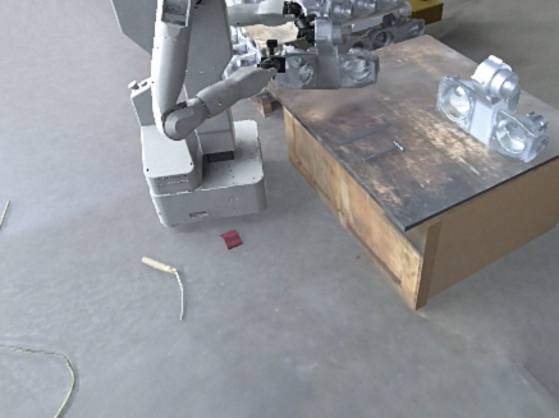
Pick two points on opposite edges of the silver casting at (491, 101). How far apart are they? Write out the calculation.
Physical size ≈ 44.3 cm
Endpoints: (452, 74), (548, 140)
Apparent size = √((548 - 452)² + (140 - 74)²) = 116 px
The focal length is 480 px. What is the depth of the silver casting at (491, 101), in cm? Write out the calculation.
Distance = focal length · physical size / apparent size = 480 · 44.3 / 116 = 183.3 cm
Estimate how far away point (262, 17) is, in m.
2.217
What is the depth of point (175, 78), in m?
1.596
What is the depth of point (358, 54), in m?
2.093
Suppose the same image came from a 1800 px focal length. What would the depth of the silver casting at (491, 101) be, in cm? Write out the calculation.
Distance = focal length · physical size / apparent size = 1800 · 44.3 / 116 = 687.4 cm
